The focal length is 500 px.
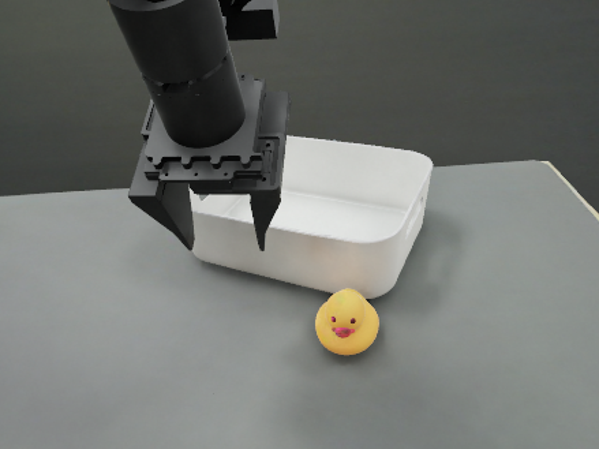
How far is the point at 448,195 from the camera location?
2.404ft

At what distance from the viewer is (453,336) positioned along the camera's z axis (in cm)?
51.4

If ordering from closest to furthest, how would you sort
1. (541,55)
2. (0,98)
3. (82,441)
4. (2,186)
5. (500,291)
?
(82,441)
(500,291)
(541,55)
(0,98)
(2,186)

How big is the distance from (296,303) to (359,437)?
0.576 feet

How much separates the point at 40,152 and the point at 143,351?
127.4cm

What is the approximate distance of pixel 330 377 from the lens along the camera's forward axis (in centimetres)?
48.2

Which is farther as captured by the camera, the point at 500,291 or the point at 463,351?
the point at 500,291

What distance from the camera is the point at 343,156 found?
0.702 metres

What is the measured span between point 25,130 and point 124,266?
1.120 meters

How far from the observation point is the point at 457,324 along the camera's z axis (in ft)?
1.729

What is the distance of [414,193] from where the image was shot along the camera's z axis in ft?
2.222

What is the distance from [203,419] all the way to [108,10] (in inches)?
47.25

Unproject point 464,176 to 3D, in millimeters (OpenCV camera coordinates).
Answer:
(253, -73, 774)

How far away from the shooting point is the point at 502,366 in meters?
0.479

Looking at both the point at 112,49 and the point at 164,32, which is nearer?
the point at 164,32

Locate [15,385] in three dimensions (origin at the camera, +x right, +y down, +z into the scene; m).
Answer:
(-0.284, 0.161, 0.499)

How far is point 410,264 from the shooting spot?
2.008 feet
